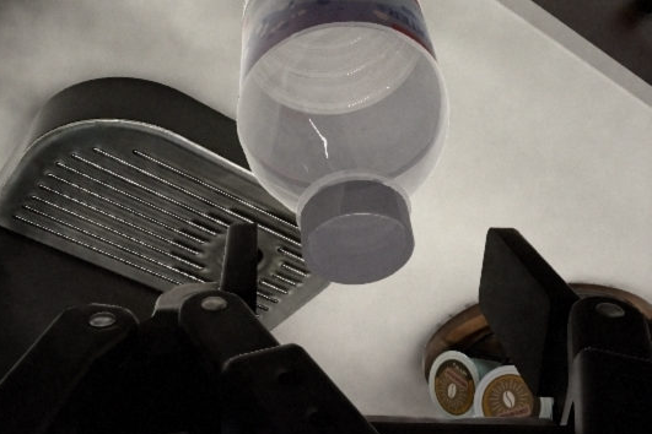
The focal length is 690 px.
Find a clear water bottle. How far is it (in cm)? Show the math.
Position in the image: (348, 23)
Opposite edges: (241, 51), (434, 51)
Apparent span = 434 - 241 = 193 px
Actual span ≈ 5.8 cm
Distance from the camera = focal length · actual span / apparent span = 690 · 5.8 / 193 = 20.7 cm
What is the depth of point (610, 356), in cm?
10.0
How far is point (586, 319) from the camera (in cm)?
11.9
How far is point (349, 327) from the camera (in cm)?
53.8
